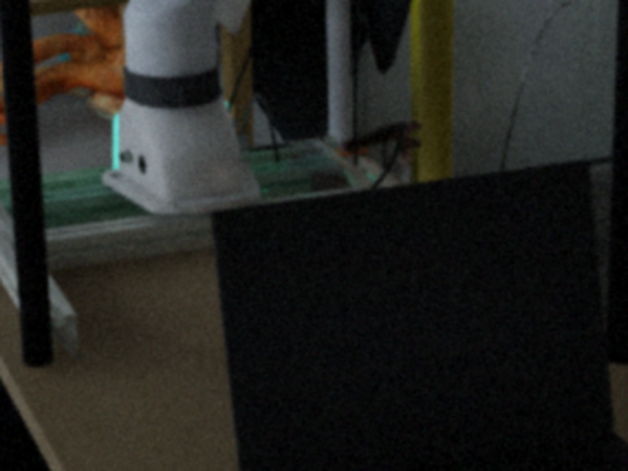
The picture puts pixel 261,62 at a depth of 3.30 metres.
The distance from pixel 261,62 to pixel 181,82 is 1.04 metres.
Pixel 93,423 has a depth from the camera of 1.83 metres.
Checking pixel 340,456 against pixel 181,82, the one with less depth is pixel 340,456.
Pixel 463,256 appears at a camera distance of 1.68 metres.
